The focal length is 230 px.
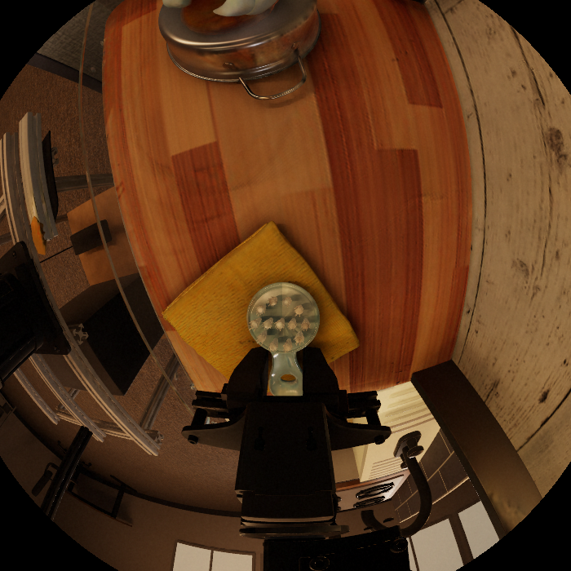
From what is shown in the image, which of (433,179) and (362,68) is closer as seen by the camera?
(362,68)

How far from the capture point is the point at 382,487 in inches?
13.51

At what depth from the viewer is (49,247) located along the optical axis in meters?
0.630

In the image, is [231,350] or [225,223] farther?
[231,350]

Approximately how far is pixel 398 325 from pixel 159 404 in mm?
437

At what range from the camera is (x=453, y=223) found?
0.422 feet

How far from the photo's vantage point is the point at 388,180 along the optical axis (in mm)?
119

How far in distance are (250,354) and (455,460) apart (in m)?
0.328

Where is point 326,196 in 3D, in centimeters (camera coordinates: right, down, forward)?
(2.3, -5.0, 12.3)

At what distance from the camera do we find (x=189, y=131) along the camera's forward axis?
0.344 feet

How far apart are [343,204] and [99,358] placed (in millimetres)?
427

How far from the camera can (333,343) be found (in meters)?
0.152

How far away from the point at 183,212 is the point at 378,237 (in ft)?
0.390

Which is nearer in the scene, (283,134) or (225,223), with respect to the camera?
(283,134)

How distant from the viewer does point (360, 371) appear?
18.0 cm

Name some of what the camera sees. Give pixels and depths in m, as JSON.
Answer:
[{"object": "light blue brush", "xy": [288, 332], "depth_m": 0.127}, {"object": "silver metal pot", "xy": [276, 46], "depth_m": 0.069}]

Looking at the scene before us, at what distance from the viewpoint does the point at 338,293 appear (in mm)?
149

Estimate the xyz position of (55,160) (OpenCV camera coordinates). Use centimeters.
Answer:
(-23.1, -12.2, 12.4)
